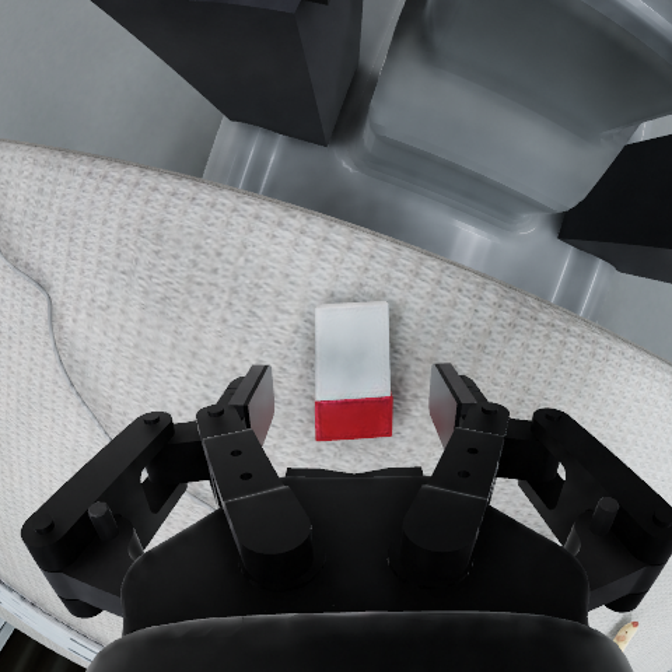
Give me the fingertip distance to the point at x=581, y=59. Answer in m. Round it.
About 0.27 meters straight-line.

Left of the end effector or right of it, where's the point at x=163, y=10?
Going by the photo, left.

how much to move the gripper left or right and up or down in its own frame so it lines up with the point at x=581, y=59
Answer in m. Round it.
Move the gripper 0.16 meters right and 0.19 meters up.

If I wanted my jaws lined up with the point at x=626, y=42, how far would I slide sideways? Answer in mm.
For the point at x=626, y=42: 166 millimeters right.

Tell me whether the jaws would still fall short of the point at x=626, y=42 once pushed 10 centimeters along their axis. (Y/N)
N

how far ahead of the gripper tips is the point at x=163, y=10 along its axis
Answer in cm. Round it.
That'd be 8 centimeters.

